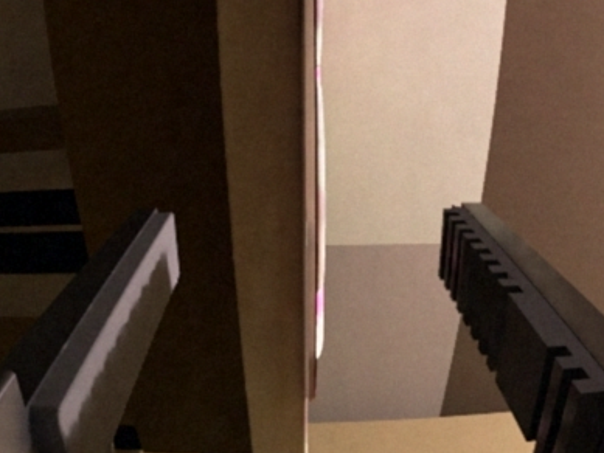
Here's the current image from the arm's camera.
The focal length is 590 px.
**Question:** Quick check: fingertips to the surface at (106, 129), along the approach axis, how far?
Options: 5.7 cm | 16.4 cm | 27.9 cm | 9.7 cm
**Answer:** 16.4 cm

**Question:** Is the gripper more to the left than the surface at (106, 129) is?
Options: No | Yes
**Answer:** No

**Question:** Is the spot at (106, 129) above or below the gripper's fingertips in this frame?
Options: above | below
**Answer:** above

